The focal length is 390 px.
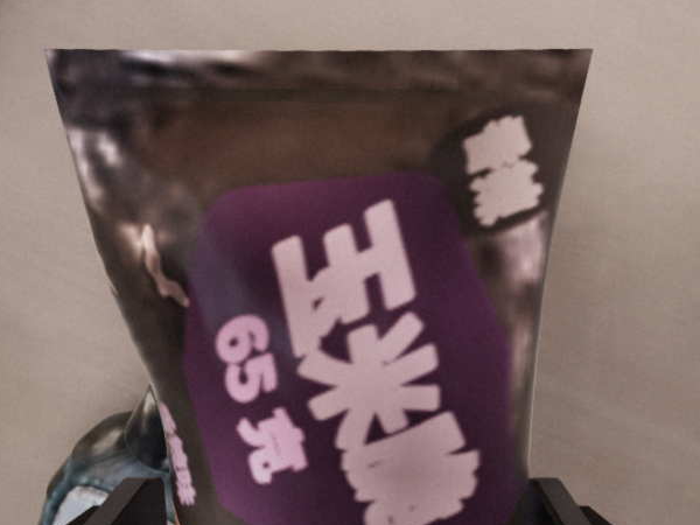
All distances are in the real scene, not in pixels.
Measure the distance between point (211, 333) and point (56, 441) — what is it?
0.177 meters

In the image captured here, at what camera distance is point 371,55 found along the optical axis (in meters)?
0.071

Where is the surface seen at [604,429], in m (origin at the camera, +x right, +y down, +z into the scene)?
(0.115, 0.075, 0.172)

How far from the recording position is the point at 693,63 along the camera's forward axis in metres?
0.145

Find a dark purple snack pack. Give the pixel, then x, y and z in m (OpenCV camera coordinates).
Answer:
(302, 443), at (-0.008, 0.031, 0.067)

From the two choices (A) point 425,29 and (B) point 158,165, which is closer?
(B) point 158,165

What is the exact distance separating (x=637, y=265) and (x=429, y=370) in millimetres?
144

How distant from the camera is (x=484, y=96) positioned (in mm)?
70

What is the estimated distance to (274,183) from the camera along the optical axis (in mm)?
66

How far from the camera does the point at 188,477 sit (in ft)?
0.250

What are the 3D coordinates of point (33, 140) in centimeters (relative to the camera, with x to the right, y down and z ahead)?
(-13.0, -5.0, 16.3)

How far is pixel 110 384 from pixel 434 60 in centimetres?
18.9

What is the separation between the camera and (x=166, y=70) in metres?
0.074

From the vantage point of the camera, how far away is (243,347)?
67 mm

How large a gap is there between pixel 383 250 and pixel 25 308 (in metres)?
0.185

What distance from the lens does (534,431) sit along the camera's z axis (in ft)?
0.571
